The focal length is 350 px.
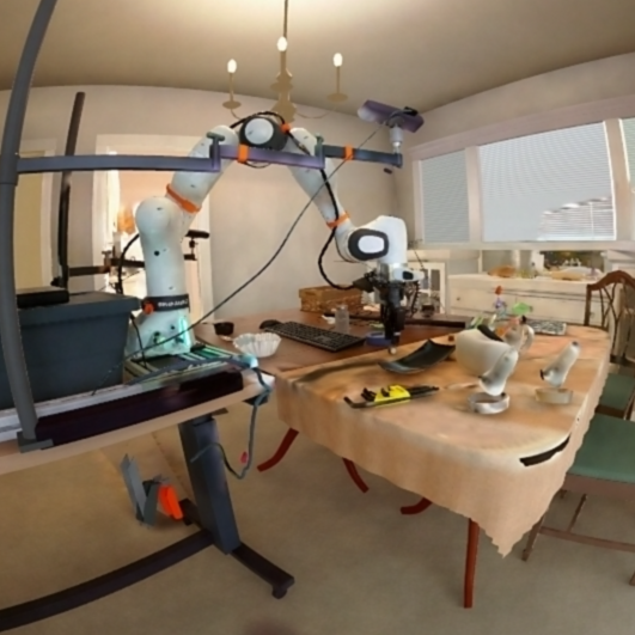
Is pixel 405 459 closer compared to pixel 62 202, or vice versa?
pixel 405 459

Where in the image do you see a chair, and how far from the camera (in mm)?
(623, 401), 1065 mm

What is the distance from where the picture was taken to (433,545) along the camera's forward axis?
3.586 ft

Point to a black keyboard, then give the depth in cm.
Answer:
[341, 343], 110.2 cm

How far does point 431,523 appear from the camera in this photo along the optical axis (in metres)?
1.22

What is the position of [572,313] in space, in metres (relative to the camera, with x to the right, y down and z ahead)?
(1.566, 0.011, 1.792)

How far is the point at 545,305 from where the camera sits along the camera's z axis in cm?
195.2

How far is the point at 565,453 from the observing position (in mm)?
471

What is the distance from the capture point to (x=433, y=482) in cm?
53.5

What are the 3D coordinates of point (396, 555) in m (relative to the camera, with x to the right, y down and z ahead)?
(0.268, 0.878, 1.075)

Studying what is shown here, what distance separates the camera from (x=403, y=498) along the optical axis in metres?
1.41

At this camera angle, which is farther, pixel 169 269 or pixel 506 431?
pixel 169 269

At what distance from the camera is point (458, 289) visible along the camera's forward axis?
2.68 metres

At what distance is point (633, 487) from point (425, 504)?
760 mm

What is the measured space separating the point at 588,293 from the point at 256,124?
1.82 m

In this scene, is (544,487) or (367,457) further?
(367,457)

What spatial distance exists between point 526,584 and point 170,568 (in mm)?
1224

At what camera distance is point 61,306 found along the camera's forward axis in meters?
0.54

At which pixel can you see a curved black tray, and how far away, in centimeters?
[421, 355], 93.6 centimeters

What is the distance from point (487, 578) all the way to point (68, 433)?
4.120ft
